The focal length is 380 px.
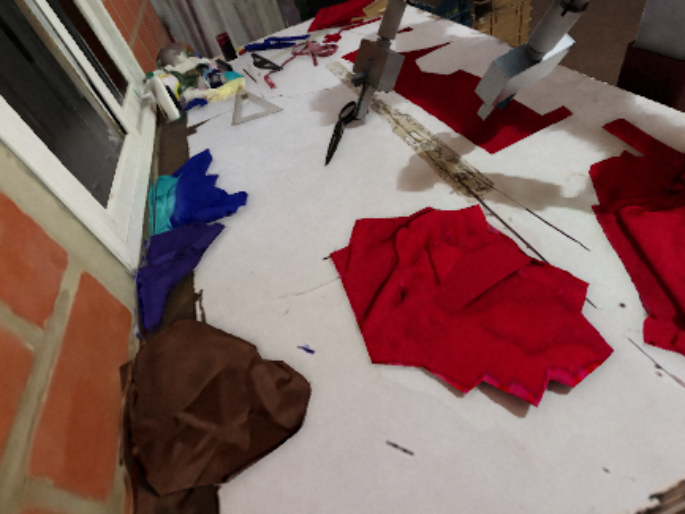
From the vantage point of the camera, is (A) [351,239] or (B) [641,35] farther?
(B) [641,35]

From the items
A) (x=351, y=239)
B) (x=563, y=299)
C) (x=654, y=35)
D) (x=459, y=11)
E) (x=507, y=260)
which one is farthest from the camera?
(x=459, y=11)

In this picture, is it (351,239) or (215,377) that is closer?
(215,377)

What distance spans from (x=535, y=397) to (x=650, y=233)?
0.30 meters

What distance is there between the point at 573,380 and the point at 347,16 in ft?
5.04

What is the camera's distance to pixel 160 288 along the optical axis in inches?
27.52

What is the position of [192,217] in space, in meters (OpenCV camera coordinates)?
(-0.339, -0.092, 0.814)

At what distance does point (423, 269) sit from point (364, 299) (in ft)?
0.33

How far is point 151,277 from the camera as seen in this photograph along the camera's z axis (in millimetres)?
703

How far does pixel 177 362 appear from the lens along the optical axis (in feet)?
1.88

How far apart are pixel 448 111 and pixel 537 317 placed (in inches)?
22.26

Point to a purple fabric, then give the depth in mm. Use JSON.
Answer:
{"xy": [195, 239], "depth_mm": 793}

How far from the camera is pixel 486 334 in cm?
51.0

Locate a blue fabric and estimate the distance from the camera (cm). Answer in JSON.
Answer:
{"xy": [206, 203], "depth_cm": 82.1}

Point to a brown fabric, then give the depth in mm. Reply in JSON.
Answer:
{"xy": [200, 407], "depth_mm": 543}

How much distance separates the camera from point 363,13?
143.9cm

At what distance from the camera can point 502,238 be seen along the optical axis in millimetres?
625

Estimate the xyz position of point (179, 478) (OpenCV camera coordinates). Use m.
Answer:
(-0.209, 0.274, 0.501)

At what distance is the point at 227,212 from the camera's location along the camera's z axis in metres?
0.81

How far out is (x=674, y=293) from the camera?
0.50 meters
